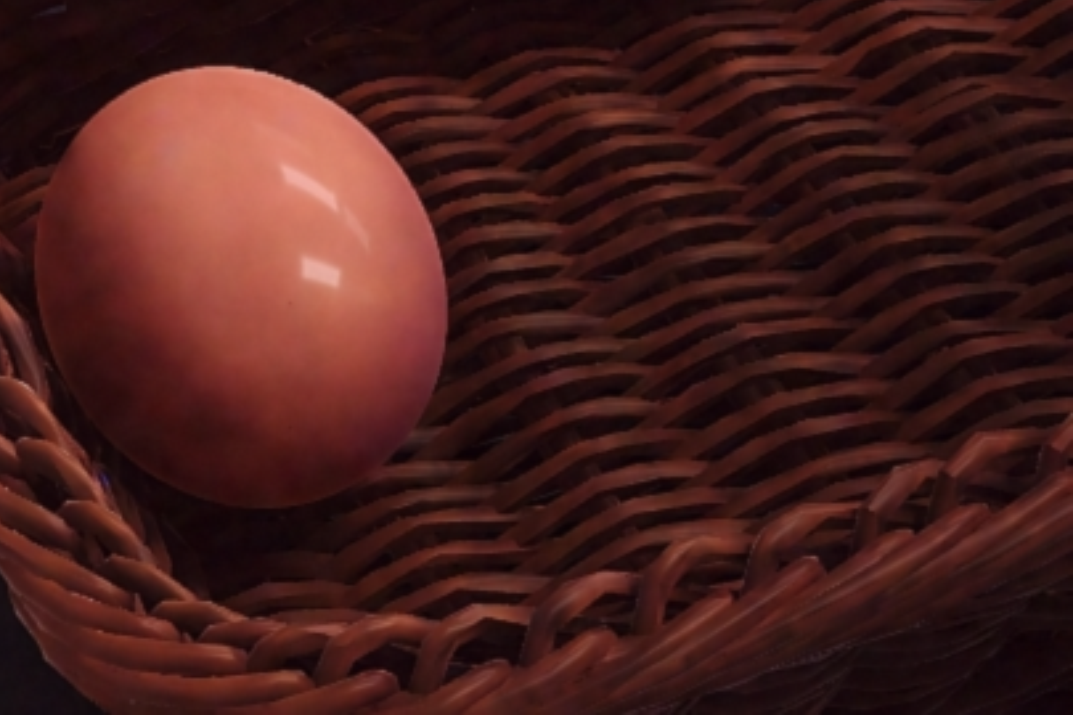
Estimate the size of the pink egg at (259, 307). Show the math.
True size ≈ 5.0 cm
Opposite edges: (82, 129), (399, 447)
Size in the image = √((399 - 82)² + (447 - 129)²) = 449 px
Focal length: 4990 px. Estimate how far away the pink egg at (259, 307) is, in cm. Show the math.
Depth = focal length · true size / size in the image = 4990 · 5.0 / 449 = 55.6 cm
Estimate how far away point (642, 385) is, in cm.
56.0
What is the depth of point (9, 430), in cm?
49.5
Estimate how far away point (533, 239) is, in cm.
58.1
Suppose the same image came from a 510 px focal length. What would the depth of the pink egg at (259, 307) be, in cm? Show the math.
Depth = focal length · true size / size in the image = 510 · 5.0 / 449 = 5.7 cm
